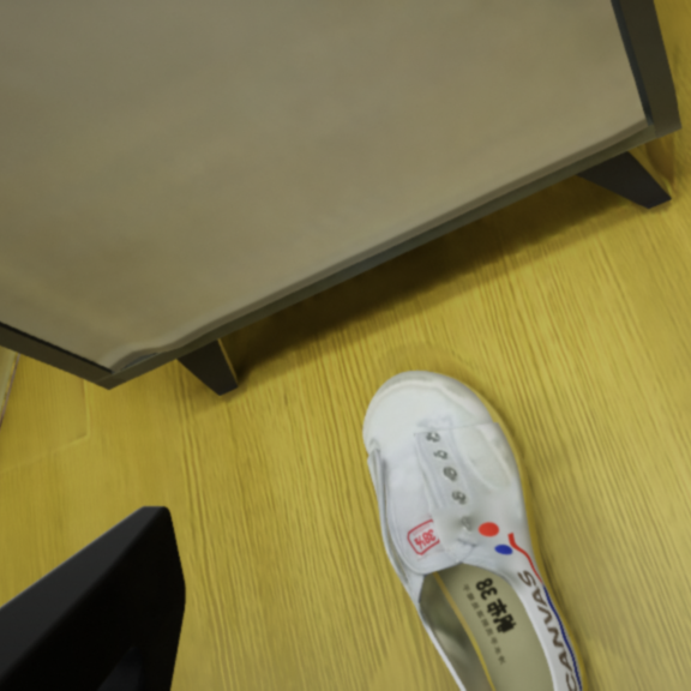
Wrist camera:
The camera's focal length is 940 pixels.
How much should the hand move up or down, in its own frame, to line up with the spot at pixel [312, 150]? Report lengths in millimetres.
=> 86 down
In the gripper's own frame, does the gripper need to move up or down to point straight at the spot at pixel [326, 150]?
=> down
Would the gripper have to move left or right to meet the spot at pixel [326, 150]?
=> left
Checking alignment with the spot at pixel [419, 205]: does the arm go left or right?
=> left
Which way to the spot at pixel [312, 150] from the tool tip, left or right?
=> left
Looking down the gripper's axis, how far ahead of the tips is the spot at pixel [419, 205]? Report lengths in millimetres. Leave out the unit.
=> 415
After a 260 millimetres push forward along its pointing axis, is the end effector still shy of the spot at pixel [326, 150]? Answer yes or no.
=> Yes
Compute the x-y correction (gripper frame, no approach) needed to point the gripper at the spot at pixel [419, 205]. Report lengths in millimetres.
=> 21 to the left; 137 down
